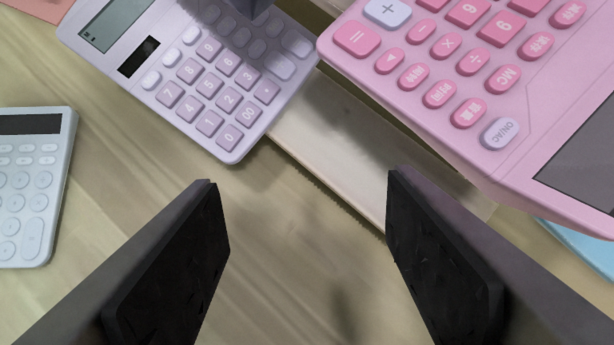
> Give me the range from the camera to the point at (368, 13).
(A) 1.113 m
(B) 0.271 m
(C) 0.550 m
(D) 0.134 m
D
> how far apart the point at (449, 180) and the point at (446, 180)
0.002 m.
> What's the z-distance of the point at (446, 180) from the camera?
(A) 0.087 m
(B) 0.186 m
B
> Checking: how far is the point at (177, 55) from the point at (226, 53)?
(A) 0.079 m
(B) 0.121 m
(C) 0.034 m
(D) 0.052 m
C
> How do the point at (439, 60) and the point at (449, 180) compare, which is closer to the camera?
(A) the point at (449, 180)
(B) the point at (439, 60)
B
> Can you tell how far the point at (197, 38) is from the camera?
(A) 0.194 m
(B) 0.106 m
A
